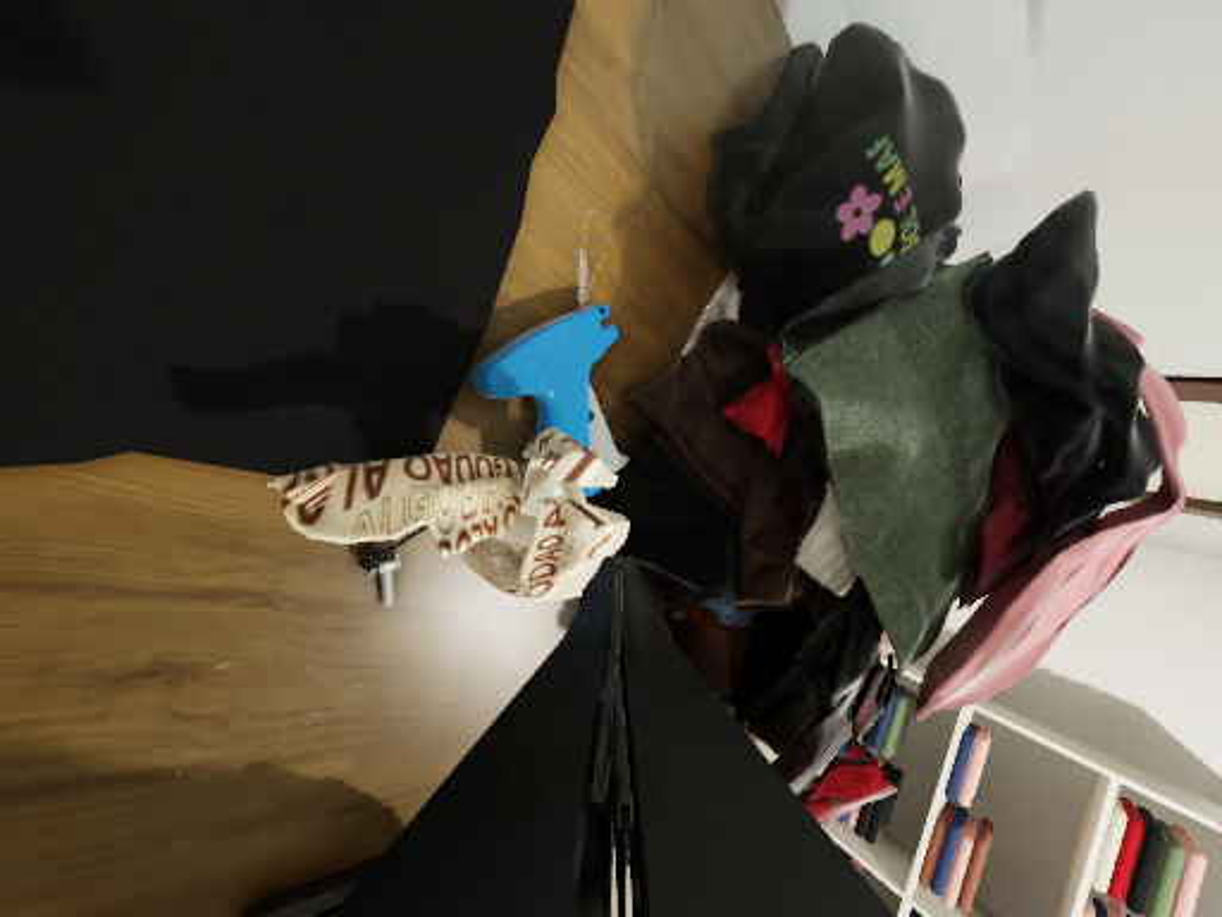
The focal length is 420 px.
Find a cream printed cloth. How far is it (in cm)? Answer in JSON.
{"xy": [428, 483], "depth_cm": 18.3}
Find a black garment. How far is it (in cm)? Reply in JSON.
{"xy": [1048, 368], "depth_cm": 23.8}
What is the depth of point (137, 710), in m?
0.188
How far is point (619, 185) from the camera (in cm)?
29.8
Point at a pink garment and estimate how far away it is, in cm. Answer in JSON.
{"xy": [1039, 586], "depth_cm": 24.4}
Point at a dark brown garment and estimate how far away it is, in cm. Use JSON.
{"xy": [714, 459], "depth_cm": 34.9}
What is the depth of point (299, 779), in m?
0.238
